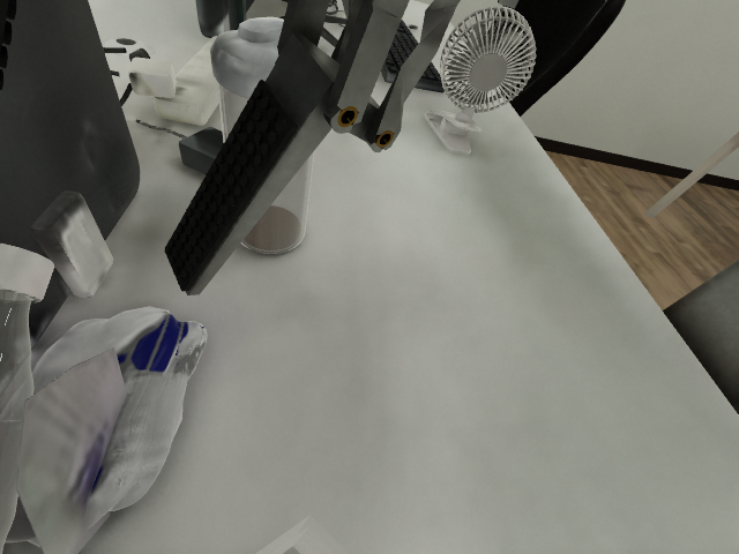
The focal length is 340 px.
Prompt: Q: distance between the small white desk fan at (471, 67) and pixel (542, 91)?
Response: about 48.2 centimetres

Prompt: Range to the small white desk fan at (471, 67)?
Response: about 48.9 centimetres

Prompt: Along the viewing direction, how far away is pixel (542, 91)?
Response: about 84.6 centimetres

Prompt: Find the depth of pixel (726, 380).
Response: about 37.0 centimetres

